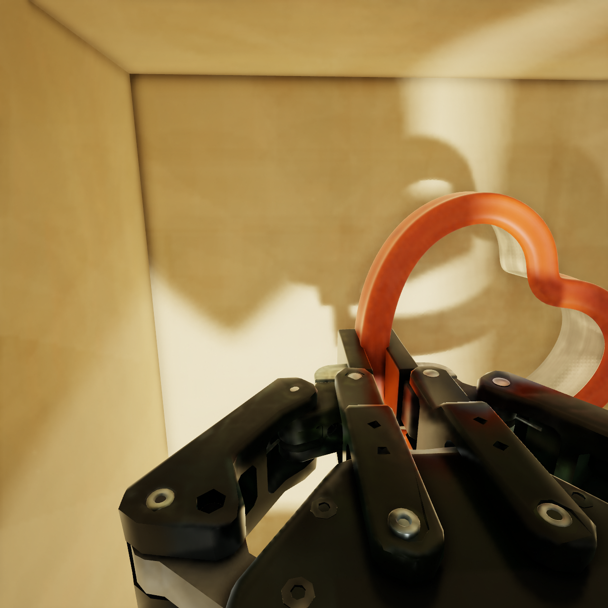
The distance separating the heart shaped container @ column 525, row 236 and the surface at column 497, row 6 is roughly 6.7cm.
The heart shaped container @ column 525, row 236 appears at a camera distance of 13.8cm.
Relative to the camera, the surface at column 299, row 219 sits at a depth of 20.0cm.
